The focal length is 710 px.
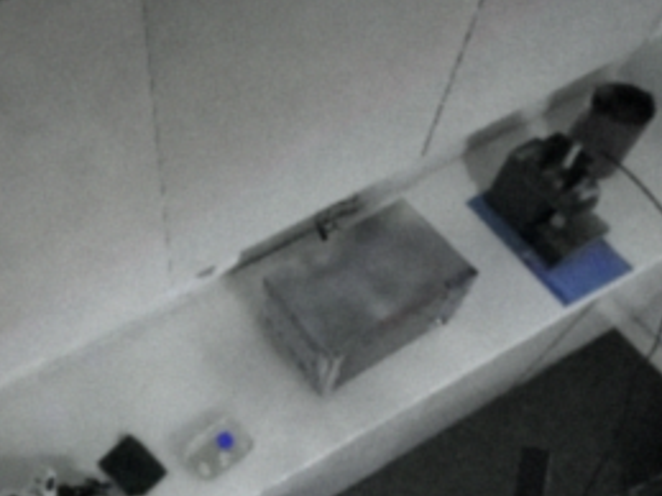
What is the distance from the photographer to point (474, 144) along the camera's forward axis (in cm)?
245.4

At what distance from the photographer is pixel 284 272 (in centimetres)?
183.6

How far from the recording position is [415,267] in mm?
1898

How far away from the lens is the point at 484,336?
2112mm

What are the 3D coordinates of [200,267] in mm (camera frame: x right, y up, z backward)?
(-250, -36, -1346)

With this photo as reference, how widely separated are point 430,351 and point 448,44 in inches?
38.73

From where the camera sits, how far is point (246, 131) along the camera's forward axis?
1.116 m

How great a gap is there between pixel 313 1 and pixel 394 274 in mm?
984

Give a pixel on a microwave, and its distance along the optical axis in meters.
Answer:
(343, 333), 1.764 meters

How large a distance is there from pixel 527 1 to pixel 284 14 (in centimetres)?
54.9

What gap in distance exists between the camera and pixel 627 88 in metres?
2.339

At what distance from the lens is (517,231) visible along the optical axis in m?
2.300

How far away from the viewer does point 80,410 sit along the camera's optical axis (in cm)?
180.8

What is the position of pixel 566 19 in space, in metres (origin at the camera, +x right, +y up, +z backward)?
(0.409, 0.418, -1.500)
